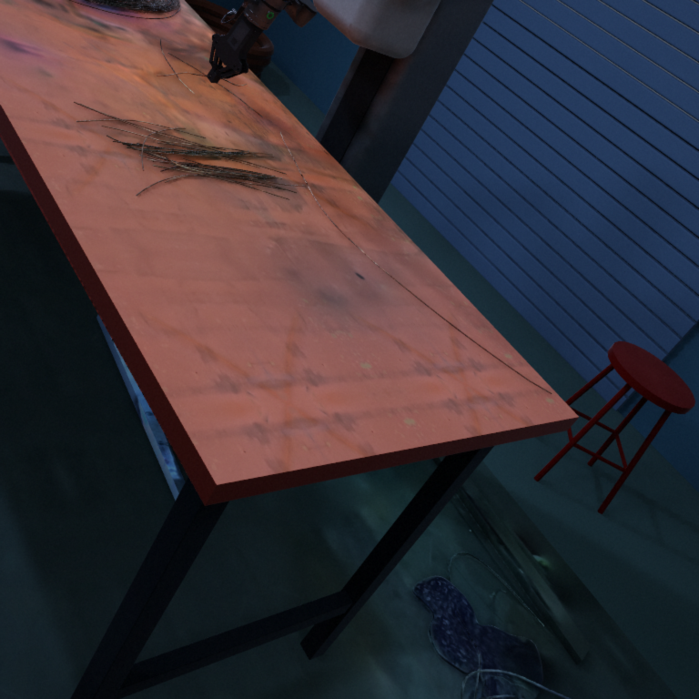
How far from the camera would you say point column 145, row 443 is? 1.76 metres.
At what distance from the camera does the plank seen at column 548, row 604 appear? 1.96 metres.
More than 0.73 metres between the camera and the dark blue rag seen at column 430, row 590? Yep.
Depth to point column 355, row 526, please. 1.88 metres.
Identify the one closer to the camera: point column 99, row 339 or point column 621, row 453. Point column 99, row 339.
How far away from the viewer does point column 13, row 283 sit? 1.97 metres.
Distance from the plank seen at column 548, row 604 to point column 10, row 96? 1.69 metres.
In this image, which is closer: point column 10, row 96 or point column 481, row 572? Point column 10, row 96.
